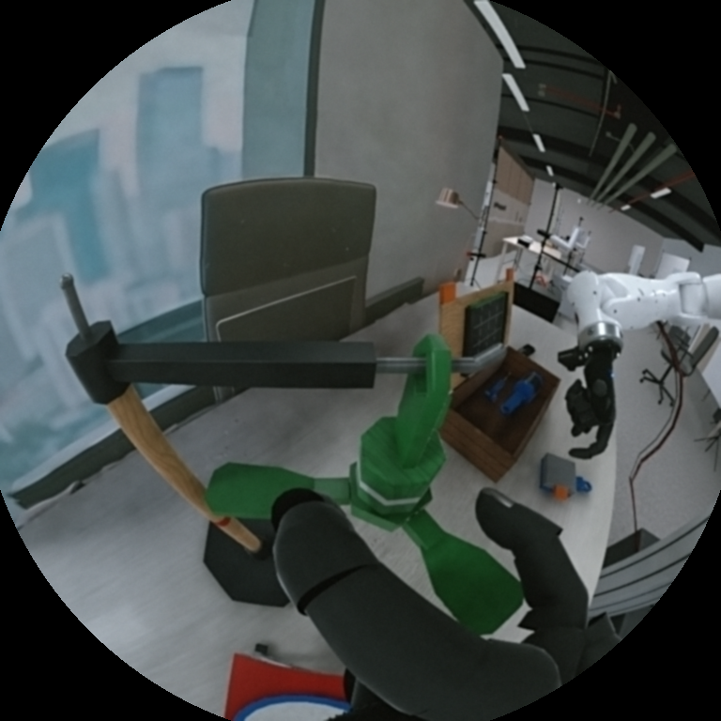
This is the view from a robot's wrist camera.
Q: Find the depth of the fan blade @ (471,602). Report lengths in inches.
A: 3.2 inches
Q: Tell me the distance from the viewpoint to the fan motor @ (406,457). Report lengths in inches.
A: 3.7 inches
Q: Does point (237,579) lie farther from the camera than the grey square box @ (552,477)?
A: No
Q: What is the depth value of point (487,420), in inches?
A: 17.4 inches
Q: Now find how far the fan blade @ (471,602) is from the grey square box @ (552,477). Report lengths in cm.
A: 35.9 centimeters
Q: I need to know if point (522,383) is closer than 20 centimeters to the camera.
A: No
